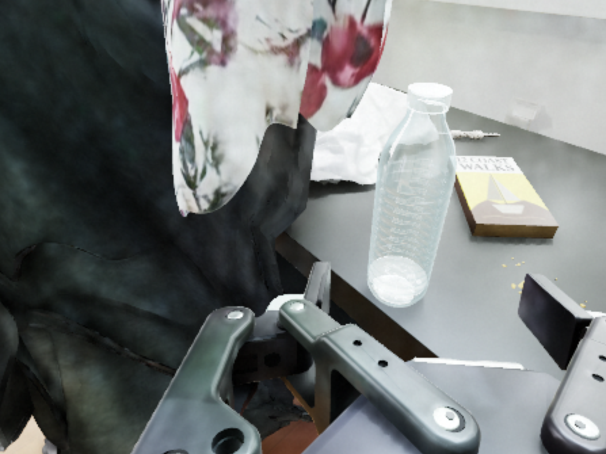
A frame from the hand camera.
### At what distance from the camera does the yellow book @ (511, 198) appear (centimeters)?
43.1 centimeters, roughly.

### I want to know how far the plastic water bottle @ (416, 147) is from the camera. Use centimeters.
Close to 22.9 centimeters.

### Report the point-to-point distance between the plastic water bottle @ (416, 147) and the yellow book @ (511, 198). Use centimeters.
About 28.5 centimeters apart.

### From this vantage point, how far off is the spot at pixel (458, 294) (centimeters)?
33.6 centimeters, roughly.

